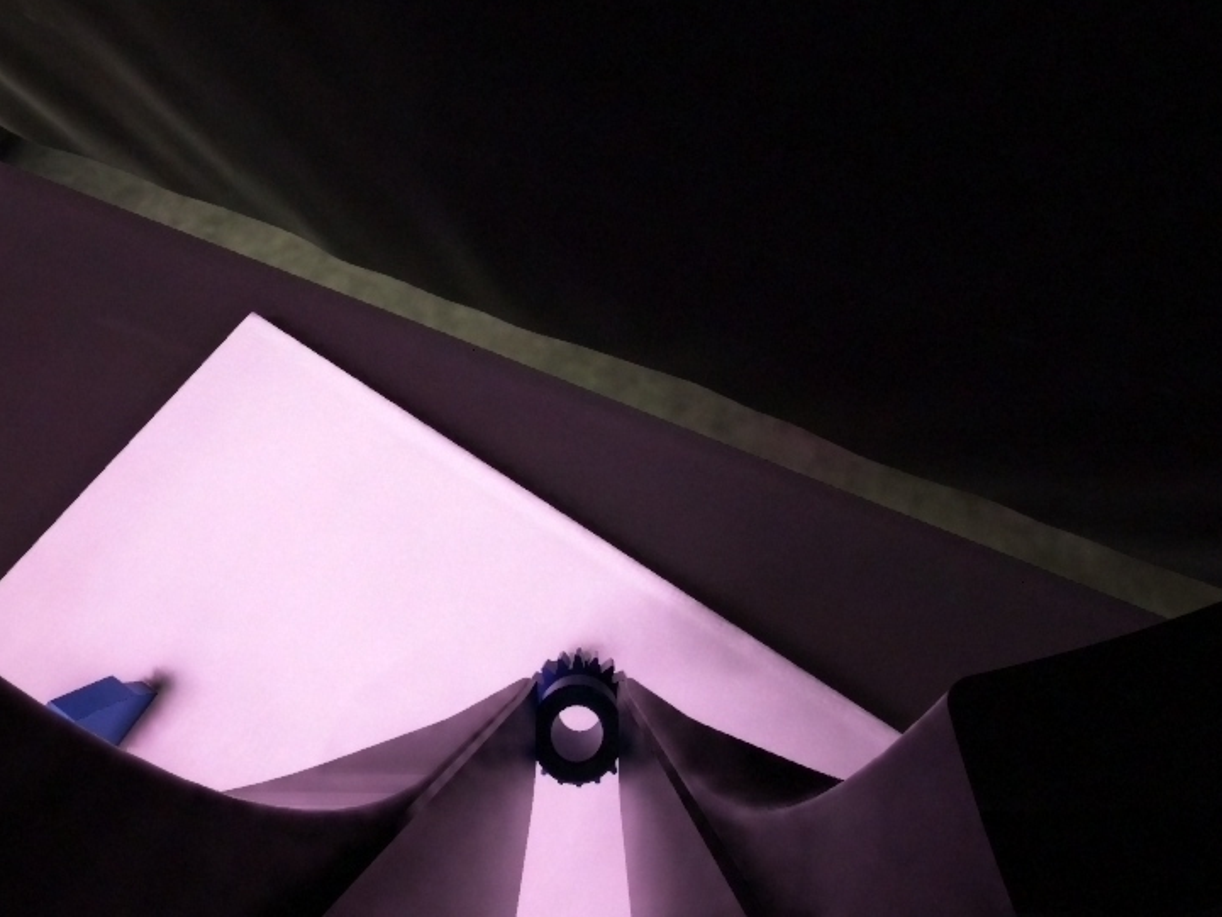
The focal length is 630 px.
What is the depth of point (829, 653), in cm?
18.4
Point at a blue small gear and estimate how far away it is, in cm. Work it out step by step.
Position in the image: (556, 748)
Endpoints: (567, 782), (581, 651)
Size in the image = √((581 − 567)² + (782 − 651)²) = 132 px
Physical size ≈ 2.2 cm
Distance = focal length × physical size / size in the image = 630 × 2.2 / 132 = 10.5 cm
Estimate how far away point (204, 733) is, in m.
0.17
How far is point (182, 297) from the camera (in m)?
0.22
